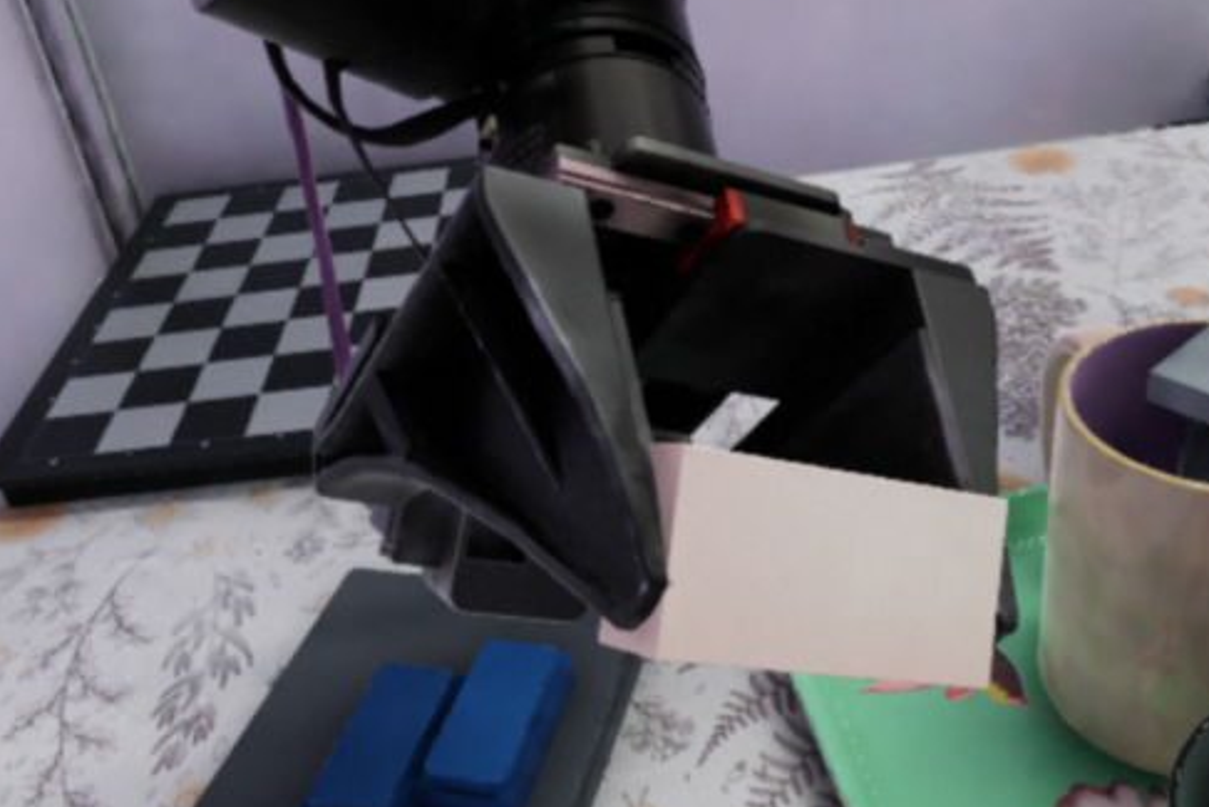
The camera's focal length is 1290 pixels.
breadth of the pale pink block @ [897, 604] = 3.2 cm
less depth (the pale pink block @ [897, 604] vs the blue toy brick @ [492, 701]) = the pale pink block
